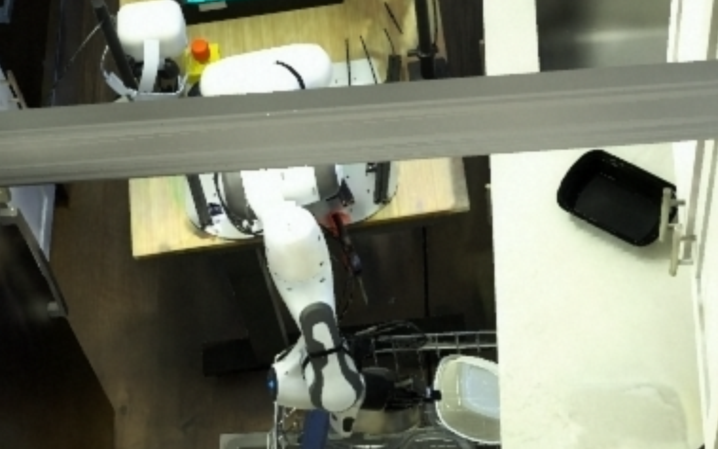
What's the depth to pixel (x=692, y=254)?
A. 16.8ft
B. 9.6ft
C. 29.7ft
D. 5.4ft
B
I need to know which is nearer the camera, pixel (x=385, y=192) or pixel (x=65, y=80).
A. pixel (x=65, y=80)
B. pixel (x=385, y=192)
B
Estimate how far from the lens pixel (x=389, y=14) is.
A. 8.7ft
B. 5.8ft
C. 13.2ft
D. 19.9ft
C
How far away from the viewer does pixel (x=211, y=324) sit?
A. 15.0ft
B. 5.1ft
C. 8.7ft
A
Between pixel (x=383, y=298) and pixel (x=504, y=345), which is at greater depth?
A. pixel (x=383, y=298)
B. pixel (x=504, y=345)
A
